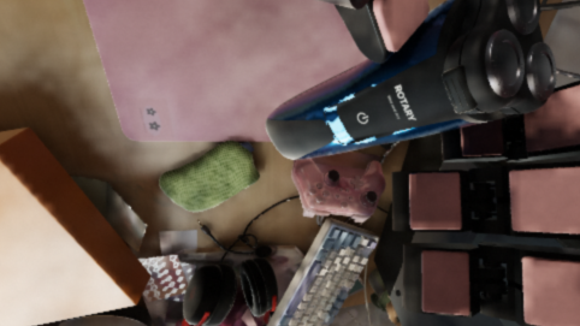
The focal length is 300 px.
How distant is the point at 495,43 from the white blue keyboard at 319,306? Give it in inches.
23.8 in.

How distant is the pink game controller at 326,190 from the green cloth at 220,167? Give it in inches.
6.1 in.

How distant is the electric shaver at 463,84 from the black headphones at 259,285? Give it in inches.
19.9 in.

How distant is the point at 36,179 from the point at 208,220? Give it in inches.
8.7 in.

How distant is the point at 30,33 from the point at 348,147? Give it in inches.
15.3 in.

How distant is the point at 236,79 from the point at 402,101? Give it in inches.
13.0 in.

